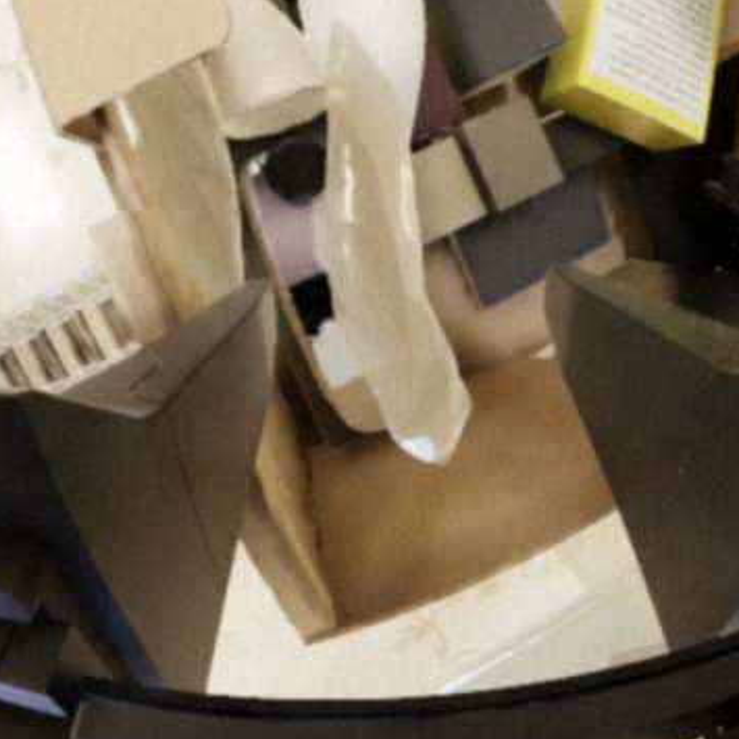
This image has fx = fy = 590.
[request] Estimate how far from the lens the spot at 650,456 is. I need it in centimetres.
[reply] Roughly 7.8 cm
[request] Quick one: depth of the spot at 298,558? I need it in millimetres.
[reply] Roughly 116 mm
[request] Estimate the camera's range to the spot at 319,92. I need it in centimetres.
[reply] Roughly 15.3 cm
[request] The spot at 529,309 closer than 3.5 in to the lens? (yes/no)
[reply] No
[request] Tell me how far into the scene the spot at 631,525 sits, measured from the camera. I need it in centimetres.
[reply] Roughly 8.5 cm
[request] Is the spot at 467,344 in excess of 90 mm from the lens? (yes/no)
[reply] Yes
